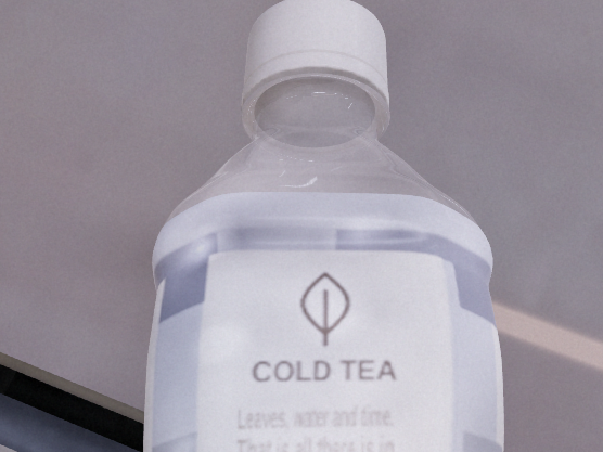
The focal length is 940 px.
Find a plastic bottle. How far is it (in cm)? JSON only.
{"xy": [337, 338], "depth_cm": 15.2}
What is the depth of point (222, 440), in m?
0.147
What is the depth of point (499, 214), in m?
0.291
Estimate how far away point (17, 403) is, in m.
0.382
